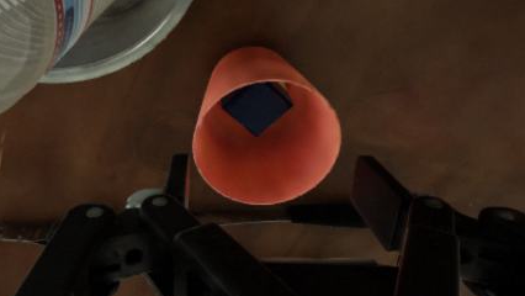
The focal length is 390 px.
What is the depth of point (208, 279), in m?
0.09
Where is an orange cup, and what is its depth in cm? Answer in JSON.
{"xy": [258, 163], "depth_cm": 24.6}
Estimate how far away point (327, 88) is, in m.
0.28
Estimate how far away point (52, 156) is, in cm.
30.5
